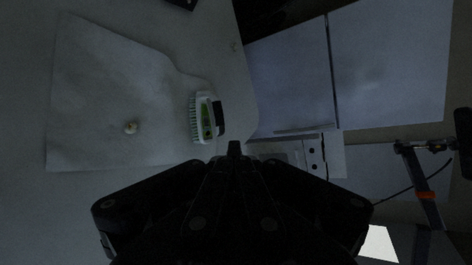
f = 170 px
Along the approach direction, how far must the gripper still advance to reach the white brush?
Approx. 17.2 cm.
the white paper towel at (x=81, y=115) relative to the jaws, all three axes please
17.3 cm left, 2.3 cm up and 4.0 cm forward from the fingertips.
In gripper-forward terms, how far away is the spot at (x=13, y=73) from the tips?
1.6 cm from the fingertips.
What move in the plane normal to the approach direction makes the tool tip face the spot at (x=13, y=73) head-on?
Move the gripper 20.0 cm left and 6.9 cm up.
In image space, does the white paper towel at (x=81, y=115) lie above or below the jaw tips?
In the photo, the white paper towel at (x=81, y=115) is above the jaw tips.
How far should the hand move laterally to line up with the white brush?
Approximately 6.4 cm left.
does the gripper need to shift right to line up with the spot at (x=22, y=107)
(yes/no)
No.
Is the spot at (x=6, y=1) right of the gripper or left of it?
Left, as far as I can tell.
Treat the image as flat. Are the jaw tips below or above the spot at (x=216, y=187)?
In the image, the jaw tips are above the spot at (x=216, y=187).
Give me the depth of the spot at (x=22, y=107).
The depth is 15.7 cm.
